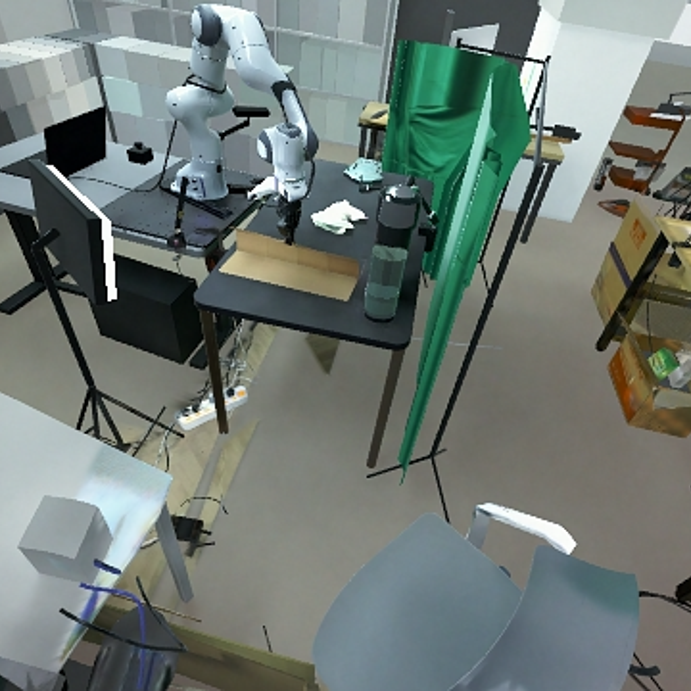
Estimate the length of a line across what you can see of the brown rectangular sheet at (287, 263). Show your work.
Real span ≈ 45.1 cm
Opposite edges: (236, 251), (358, 280)
Apparent span = sqrt((358 - 236)^2 + (280 - 251)^2) = 125 px
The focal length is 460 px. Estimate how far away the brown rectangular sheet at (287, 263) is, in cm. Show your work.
Distance = focal length * real span / apparent span = 460 * 45.1 / 125 = 166.0 cm
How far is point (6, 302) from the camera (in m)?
2.298
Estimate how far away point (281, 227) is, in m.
1.405
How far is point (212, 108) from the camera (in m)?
1.648
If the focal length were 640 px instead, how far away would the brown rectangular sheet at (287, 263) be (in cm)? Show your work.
Distance = focal length * real span / apparent span = 640 * 45.1 / 125 = 230.9 cm
